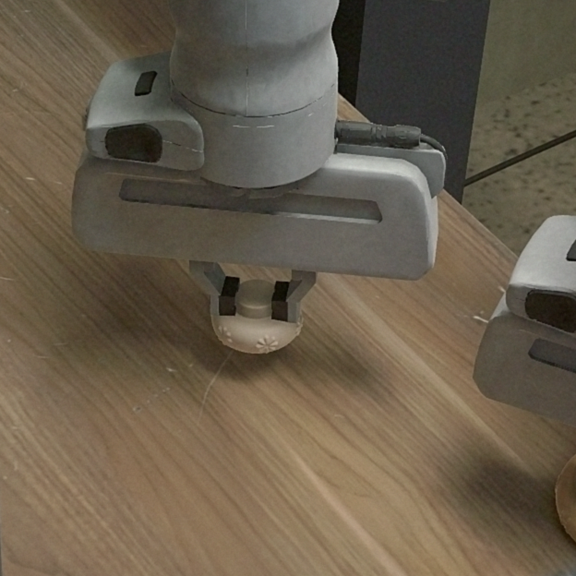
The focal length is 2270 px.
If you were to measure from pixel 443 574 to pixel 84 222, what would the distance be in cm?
27.3

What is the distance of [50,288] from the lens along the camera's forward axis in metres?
1.354

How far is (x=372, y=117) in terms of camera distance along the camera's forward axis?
1983mm

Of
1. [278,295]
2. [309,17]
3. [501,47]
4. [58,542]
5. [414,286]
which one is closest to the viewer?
[309,17]

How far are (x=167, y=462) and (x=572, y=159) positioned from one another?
5.727ft

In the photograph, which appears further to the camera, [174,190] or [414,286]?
[414,286]

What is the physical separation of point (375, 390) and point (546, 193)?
1595 mm

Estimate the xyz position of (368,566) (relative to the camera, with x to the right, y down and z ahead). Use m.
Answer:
(0.043, 0.147, 1.201)

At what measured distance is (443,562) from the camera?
1.206 m

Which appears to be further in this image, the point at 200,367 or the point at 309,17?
the point at 200,367

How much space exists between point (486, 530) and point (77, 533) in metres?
0.220

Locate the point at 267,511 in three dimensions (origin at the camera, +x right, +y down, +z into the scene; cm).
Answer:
(-1.1, 12.1, 122.7)

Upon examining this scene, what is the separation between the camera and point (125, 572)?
3.896 feet

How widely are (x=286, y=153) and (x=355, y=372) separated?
18.9 centimetres

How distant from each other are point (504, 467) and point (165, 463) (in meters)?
0.188

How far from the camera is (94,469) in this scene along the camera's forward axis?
124.3 cm

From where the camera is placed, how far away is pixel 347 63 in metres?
1.947

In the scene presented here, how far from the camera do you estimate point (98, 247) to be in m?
1.257

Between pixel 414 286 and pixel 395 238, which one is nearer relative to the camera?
pixel 395 238

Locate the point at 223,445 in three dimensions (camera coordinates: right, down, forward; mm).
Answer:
(-36, 88, 1263)

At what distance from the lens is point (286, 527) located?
47.98 inches

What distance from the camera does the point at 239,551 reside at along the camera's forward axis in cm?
120.4

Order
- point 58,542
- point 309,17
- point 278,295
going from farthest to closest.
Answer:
point 278,295 > point 58,542 > point 309,17
